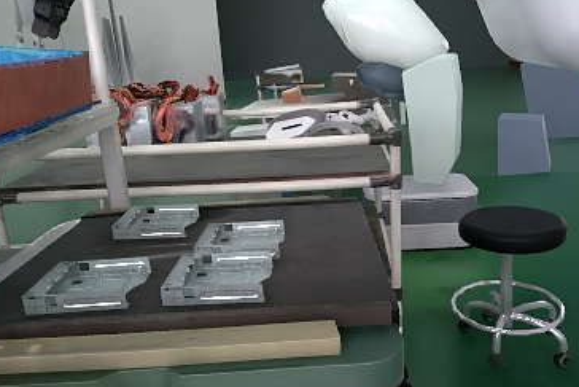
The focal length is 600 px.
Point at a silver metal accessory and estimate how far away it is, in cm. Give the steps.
Location: (164, 217)
Edge pixels: (114, 223), (197, 220)
Span in the image = sqrt((197 - 114)^2 + (223 - 220)^2) = 83 px
Actual span ≈ 13.9 cm
Depth = focal length * actual span / span in the image = 600 * 13.9 / 83 = 100.5 cm
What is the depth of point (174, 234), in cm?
94.8
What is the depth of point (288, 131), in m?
1.942
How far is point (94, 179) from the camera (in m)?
1.715
